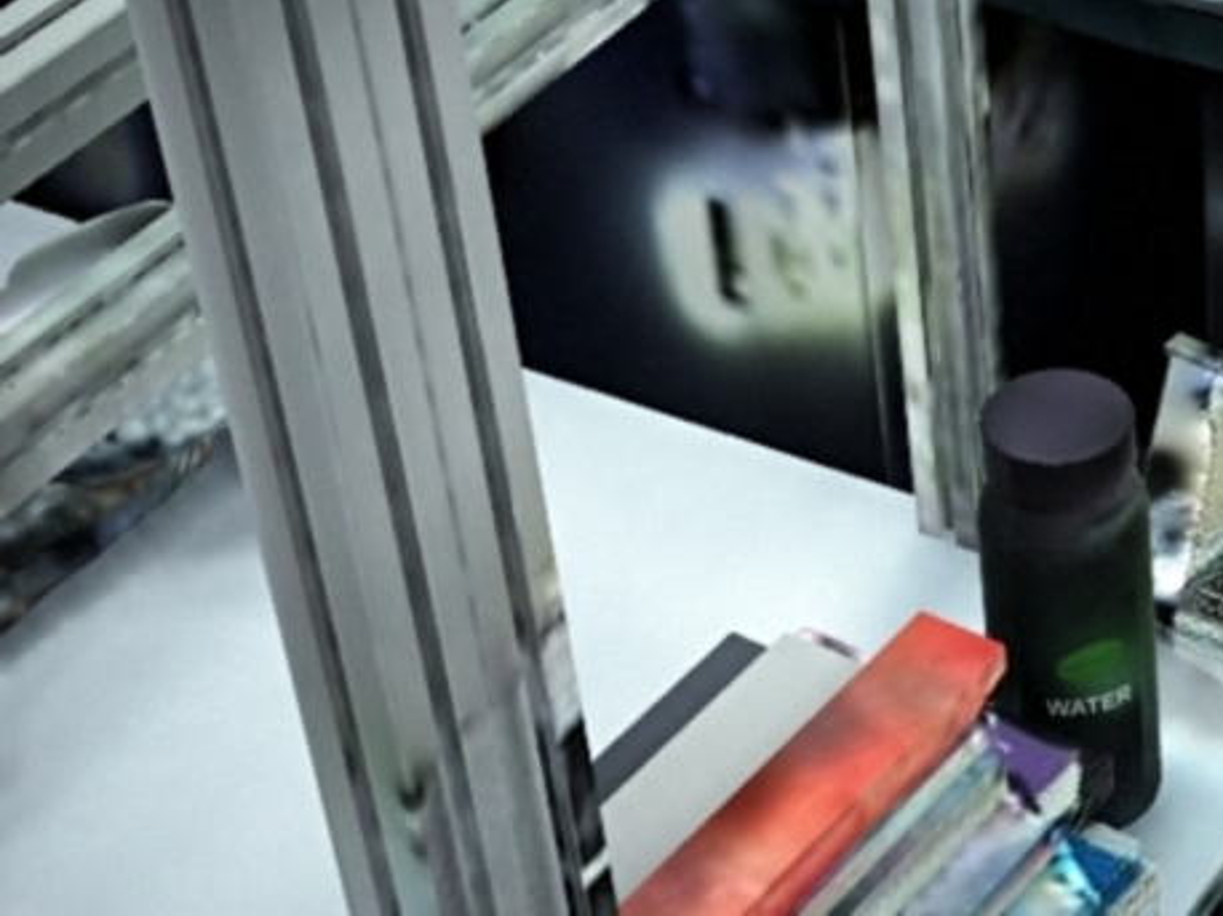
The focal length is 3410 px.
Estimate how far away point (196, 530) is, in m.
1.86
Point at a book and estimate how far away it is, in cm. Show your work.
Pixel: (871, 725)
Edge pixels: (780, 747), (864, 833)
Size in pixels = sqrt((864 - 780)**2 + (833 - 747)**2) = 120 px
Real size ~ 5.0 cm
Distance = focal length * real size / size in pixels = 3410 * 5.0 / 120 = 142.1 cm
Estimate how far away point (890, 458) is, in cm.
268.0
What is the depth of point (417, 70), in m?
0.92
